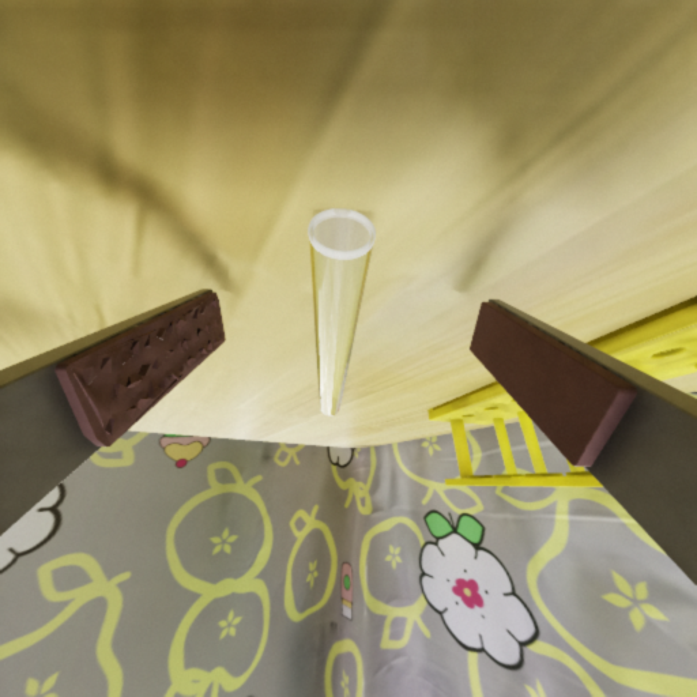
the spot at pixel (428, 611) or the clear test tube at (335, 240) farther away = The spot at pixel (428, 611)
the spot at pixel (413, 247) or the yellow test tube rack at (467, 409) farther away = The yellow test tube rack at (467, 409)
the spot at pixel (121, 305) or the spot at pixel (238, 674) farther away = The spot at pixel (238, 674)
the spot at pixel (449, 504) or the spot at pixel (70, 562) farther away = The spot at pixel (449, 504)
